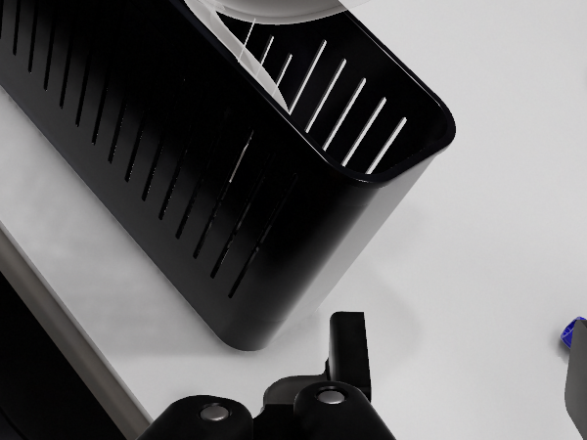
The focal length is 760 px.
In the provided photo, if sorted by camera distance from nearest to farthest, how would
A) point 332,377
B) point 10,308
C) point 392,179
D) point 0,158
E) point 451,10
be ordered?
point 332,377, point 392,179, point 0,158, point 451,10, point 10,308

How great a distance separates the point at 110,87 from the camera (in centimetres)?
27.7

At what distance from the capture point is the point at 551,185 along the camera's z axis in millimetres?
450

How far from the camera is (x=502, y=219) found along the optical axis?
413 millimetres

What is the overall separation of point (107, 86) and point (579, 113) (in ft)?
1.144

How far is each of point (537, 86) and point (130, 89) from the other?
0.332 m

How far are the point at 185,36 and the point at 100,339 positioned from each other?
0.116m

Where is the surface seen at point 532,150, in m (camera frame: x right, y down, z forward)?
(0.146, -0.042, 0.465)

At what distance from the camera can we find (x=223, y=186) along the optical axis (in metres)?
0.255

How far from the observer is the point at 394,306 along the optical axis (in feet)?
1.133

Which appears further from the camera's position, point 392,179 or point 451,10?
point 451,10

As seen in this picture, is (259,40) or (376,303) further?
(376,303)

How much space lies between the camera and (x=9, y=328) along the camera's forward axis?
104.1cm

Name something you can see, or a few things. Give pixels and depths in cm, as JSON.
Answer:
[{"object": "black container", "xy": [63, 41], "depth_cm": 28.5}]

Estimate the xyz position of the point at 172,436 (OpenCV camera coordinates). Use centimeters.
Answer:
(-1.7, 3.1, 10.9)

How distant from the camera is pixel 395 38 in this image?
482 millimetres

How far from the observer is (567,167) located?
46.8 centimetres

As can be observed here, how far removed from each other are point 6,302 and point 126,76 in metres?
0.882
